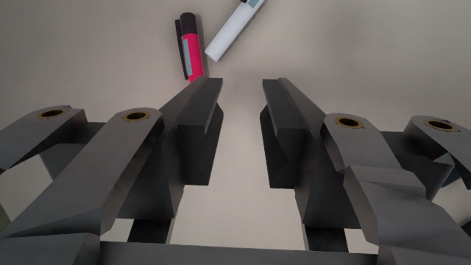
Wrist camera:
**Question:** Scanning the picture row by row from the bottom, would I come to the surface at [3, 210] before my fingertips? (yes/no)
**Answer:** Yes.

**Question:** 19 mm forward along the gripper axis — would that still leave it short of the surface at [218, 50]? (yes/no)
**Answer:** Yes.

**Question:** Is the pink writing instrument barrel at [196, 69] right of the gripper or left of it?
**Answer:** left

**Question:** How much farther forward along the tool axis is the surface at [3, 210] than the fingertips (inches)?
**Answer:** 4.1

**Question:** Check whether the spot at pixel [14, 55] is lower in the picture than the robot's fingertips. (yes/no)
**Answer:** No.

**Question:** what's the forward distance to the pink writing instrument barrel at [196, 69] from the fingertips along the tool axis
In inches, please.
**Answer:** 1.6

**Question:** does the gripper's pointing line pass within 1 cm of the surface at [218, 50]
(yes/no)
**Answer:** No.

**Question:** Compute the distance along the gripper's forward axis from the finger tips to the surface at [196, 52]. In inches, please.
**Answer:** 1.8

